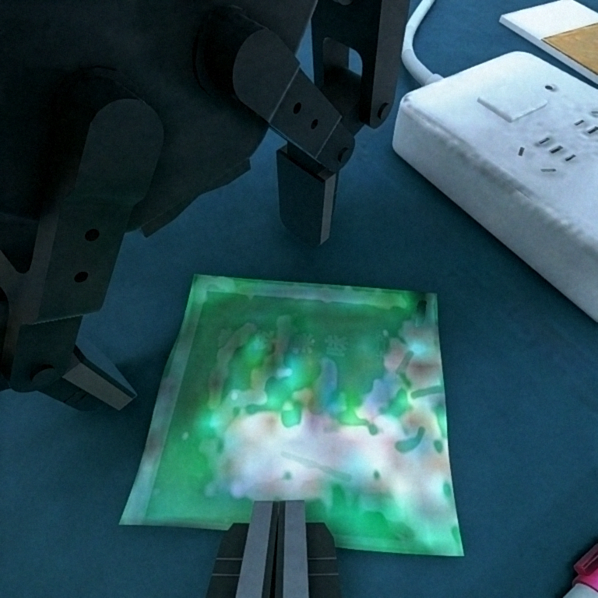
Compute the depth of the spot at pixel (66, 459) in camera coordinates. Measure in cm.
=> 12.1cm.
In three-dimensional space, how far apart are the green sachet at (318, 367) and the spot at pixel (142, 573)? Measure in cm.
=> 7.8cm.
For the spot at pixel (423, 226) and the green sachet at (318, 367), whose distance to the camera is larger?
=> The spot at pixel (423, 226).
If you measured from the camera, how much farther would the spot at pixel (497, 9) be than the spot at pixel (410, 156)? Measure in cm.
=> 10.1cm.
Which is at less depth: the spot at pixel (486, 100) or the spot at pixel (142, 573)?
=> The spot at pixel (142, 573).
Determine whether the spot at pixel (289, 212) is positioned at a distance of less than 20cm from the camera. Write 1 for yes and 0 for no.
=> 1
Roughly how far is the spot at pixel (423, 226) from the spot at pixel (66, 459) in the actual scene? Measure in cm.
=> 16.5cm.
